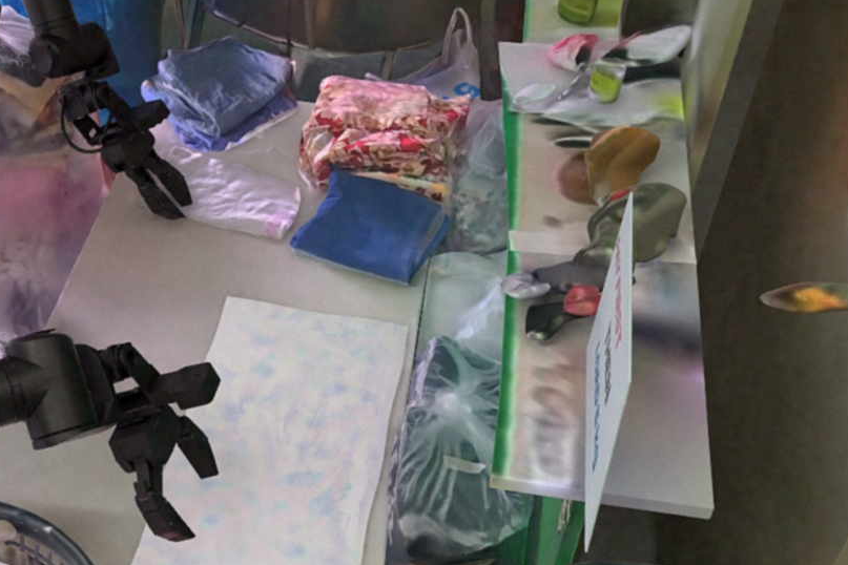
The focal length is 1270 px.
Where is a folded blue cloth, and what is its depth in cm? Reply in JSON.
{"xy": [225, 105], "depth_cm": 247.6}
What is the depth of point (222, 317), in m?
2.116
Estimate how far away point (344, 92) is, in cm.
242.5
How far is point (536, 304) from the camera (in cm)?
144.8
